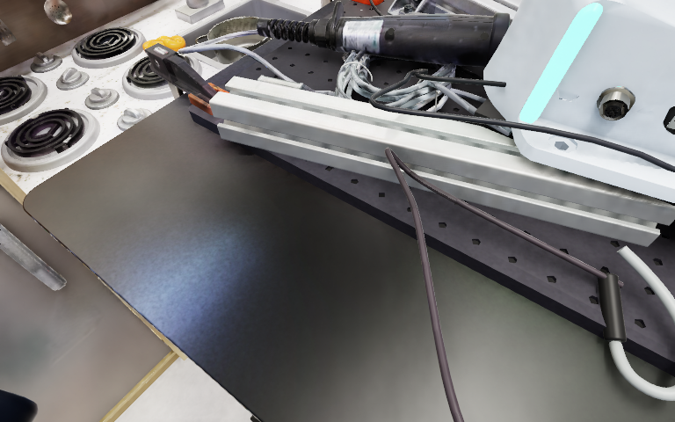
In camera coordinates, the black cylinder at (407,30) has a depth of 36.3 cm.
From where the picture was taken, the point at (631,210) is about 24.4 cm away.
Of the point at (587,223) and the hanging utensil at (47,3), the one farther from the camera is the hanging utensil at (47,3).
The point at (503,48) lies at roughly 28.0 cm from the camera.
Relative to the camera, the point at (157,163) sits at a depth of 35.2 cm.
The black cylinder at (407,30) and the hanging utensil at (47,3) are 68.5 cm apart.
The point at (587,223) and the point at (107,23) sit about 95.2 cm from each other.
